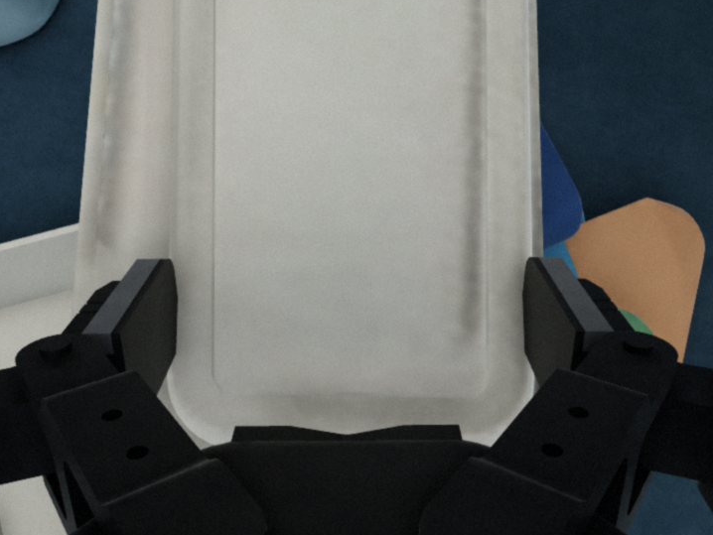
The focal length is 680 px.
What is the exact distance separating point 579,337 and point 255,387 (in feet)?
0.231

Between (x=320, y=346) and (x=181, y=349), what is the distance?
31 millimetres

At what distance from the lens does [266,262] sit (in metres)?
0.154

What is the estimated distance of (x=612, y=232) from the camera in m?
0.250

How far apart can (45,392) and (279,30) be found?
10.4 cm

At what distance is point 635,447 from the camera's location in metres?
0.090

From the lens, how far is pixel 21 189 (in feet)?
0.936

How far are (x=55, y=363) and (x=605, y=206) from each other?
24.5cm

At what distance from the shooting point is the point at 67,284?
0.271 metres

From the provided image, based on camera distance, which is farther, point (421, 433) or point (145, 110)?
point (145, 110)

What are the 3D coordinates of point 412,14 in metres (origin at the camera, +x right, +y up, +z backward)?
(0.014, 0.061, -0.165)

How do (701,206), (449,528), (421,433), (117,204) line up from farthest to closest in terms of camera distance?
(701,206) > (117,204) > (421,433) > (449,528)

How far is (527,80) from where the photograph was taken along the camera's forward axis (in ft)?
0.566

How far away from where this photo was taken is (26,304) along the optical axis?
0.894 feet

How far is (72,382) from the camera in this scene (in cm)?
10.0

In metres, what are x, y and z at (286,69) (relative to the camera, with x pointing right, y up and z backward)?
(-0.017, 0.047, -0.162)

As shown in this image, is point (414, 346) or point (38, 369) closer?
point (38, 369)

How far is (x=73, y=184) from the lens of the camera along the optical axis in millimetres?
286

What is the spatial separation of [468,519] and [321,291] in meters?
0.092

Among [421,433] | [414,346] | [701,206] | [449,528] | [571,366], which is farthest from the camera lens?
[701,206]

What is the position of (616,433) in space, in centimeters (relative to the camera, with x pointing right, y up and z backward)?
(3.1, -2.0, -8.0)
